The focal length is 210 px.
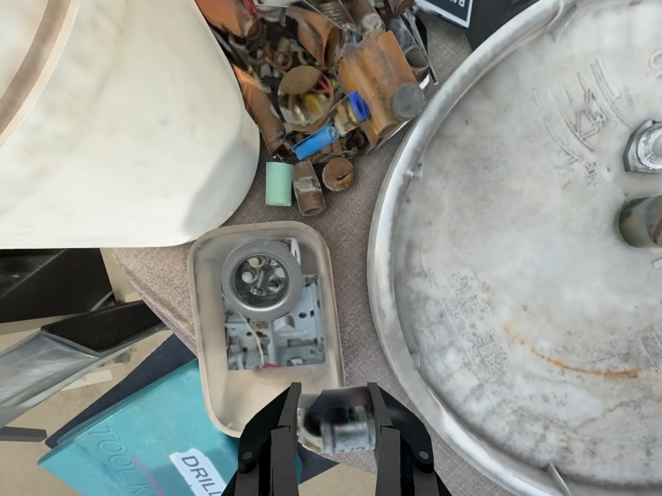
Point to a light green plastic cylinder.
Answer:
[281,197]

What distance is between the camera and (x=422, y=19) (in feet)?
0.653

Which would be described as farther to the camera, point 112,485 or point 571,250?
point 112,485

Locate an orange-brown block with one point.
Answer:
[395,88]

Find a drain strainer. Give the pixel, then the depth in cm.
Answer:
(253,285), 16.7 cm

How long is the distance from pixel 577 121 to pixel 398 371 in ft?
0.831

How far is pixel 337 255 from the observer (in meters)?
0.202

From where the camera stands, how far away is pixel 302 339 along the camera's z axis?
171 mm

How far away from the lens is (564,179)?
0.178 m

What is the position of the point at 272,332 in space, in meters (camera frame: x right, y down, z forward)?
(-0.048, 0.069, 0.172)

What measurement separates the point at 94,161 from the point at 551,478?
38.5 centimetres

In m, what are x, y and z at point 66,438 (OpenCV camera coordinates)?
(-0.539, 0.388, 0.429)

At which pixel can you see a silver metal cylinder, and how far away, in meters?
(330,427), 0.111 meters

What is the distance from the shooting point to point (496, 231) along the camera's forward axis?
0.605ft

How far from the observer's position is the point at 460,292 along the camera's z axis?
0.620 feet

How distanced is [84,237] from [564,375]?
370 mm

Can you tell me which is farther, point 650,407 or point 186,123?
point 650,407

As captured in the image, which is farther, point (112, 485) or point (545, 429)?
point (112, 485)

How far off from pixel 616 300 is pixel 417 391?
19.3cm

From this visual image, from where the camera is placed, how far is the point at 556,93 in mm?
171

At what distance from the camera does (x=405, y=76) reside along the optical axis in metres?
0.158
